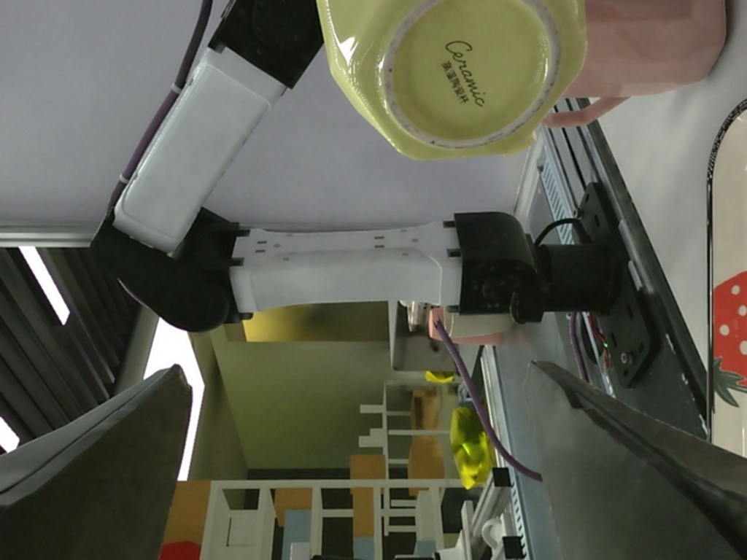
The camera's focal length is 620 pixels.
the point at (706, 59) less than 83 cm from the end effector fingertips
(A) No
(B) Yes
(B) Yes
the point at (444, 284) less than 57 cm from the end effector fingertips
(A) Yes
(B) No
(A) Yes
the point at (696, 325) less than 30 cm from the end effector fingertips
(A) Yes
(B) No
(B) No
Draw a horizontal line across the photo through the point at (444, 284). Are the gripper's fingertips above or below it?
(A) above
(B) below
(B) below
